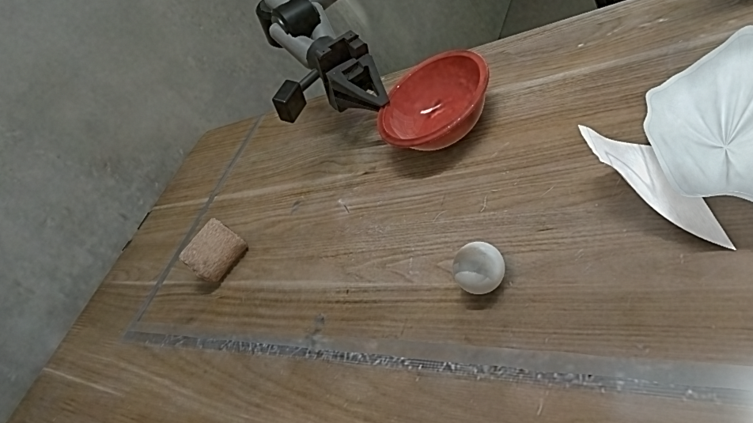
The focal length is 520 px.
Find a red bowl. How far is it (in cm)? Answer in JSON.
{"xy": [416, 118], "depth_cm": 70.4}
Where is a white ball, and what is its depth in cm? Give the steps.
Pixel: (477, 264)
Edge pixels: (452, 268), (504, 268)
Size in the image = 504 - 452 = 52 px
Physical size: about 4.7 cm
Depth = focal length * physical size / size in the image = 520 * 4.7 / 52 = 47.0 cm
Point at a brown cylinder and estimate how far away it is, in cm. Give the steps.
Pixel: (220, 238)
Edge pixels: (194, 272), (231, 230)
Size in the image = sqrt((231 - 194)^2 + (272 - 230)^2) = 56 px
Physical size: about 7.6 cm
Depth = focal length * physical size / size in the image = 520 * 7.6 / 56 = 70.6 cm
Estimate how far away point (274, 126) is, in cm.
98.6
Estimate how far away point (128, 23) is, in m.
1.08
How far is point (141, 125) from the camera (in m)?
1.08
